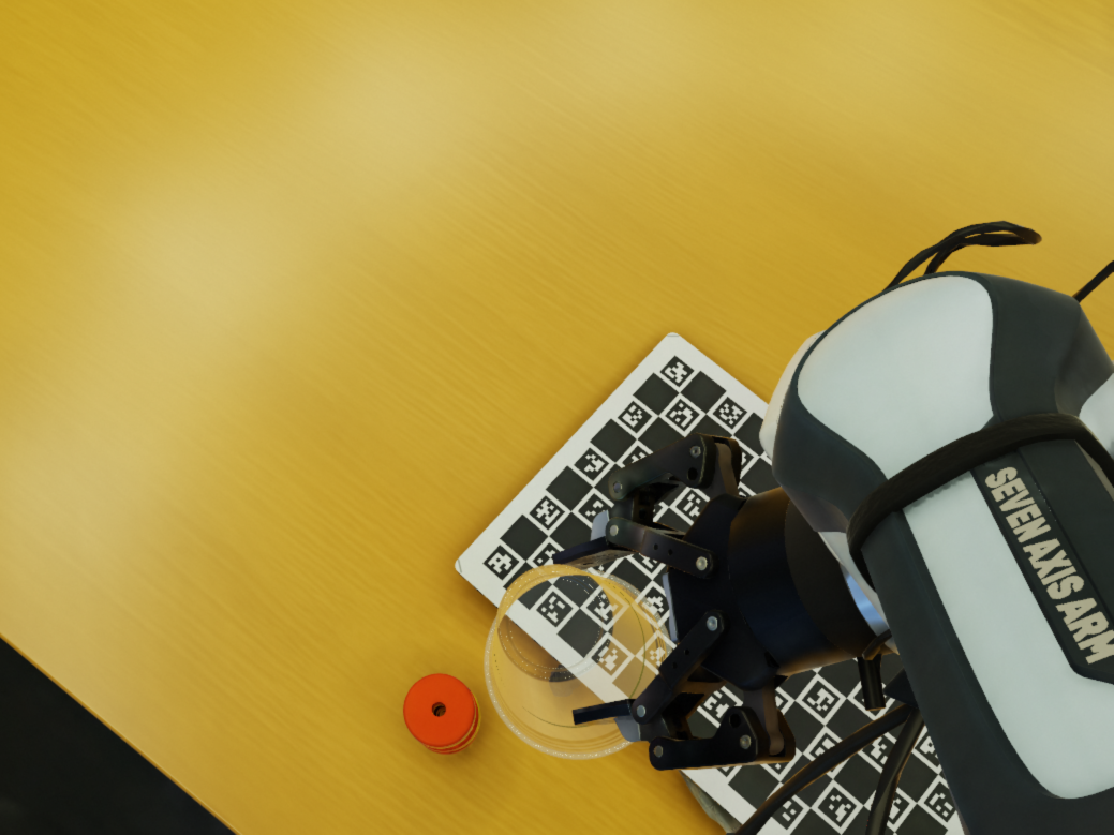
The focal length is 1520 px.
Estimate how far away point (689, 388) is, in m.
0.91
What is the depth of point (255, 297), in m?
0.96
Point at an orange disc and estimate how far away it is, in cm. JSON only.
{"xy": [420, 709], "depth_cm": 80.4}
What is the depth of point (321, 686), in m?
0.87
